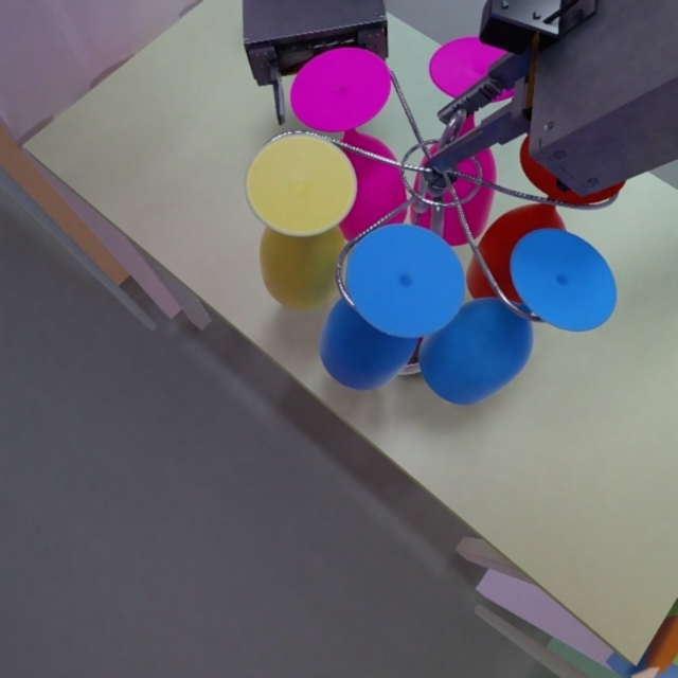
- Which is closer to where the photo was taken from, the silver metal wine glass rack at (x=420, y=203) or the spot at pixel (x=367, y=238)?
- The spot at pixel (x=367, y=238).
- how far between the silver metal wine glass rack at (x=420, y=203) and the yellow wine glass at (x=282, y=174)
Answer in mm.
- 155mm.
- Depth to the blue wine glass at (x=414, y=287), please. Answer in mm.
- 324mm.
- What distance is the pink wine glass at (x=349, y=83) from the camera at, in mm?
- 388mm.
- What's the distance to the yellow wine glass at (x=282, y=174) from the camera position, in mm?
- 353mm.
- Judge whether the spot at pixel (x=531, y=94) lies more than 200mm away from the camera. Return a boolean.
- True
